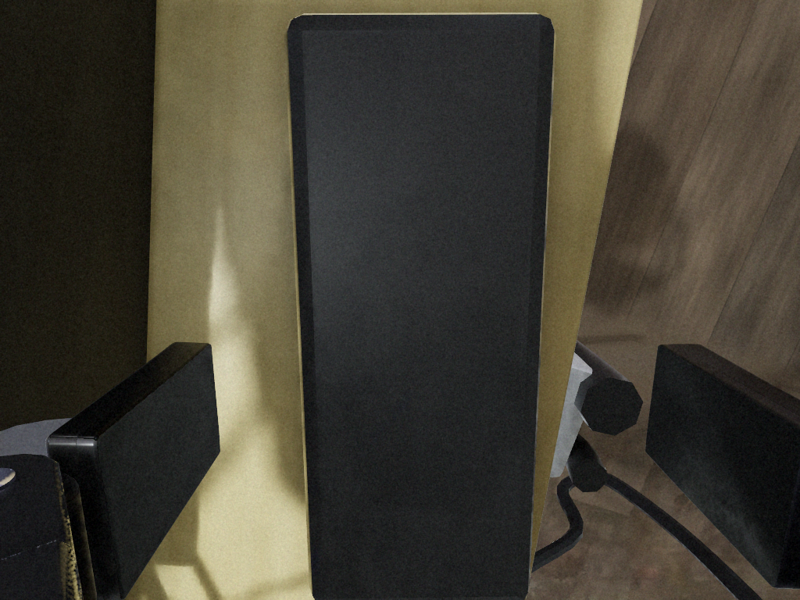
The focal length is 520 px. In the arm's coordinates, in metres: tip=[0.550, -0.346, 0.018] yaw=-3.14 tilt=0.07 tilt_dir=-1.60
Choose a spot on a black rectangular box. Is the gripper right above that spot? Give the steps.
Black rectangular box: at (395, 282)
Going straight down, the gripper lands at: (424, 332)
Gap right in the image ≈ -0.007 m
Gap up in the image ≈ 0.013 m
Image right, in the arm's axes = (cos(yaw), sin(yaw)) = (cos(-3.14), sin(-3.14)) = (-1.000, -0.002)
Image up, in the arm's axes = (-sin(yaw), cos(yaw)) = (0.002, -1.000)
Move = gap right × image right + gap up × image up = -0.007 × (-1.000, -0.002) + 0.013 × (0.002, -1.000) = (0.007, -0.013) m
New position = tip + move = (0.550, -0.346) + (0.007, -0.013) = (0.557, -0.359) m
Length of the move = √(0.007² + (-0.013)²) = 0.015 m
Lined up (within 0.02 m)? 0.015 < 0.02, so yes
